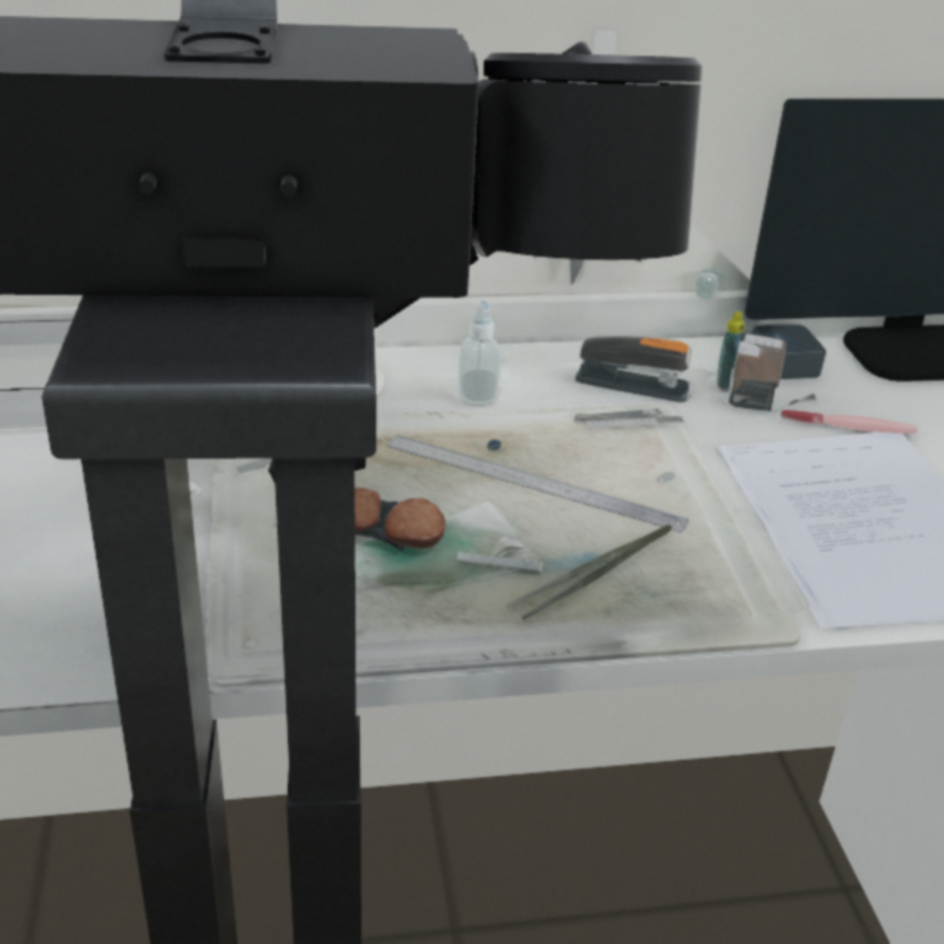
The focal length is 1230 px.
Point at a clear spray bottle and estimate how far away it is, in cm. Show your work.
Position in the image: (475, 373)
Edges: (479, 339), (479, 403)
Size in pixels = 403 - 339 = 64 px
Physical size ≈ 7.4 cm
Distance from the camera = focal length · physical size / size in pixels = 1230 · 7.4 / 64 = 142.2 cm
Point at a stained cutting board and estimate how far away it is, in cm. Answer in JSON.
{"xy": [397, 633], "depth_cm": 104.0}
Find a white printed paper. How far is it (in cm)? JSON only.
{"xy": [854, 533], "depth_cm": 119.9}
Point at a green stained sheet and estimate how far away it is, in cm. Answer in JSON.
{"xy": [460, 527], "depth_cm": 116.8}
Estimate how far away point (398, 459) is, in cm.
126.4
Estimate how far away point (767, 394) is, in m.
1.411
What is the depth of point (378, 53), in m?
0.643
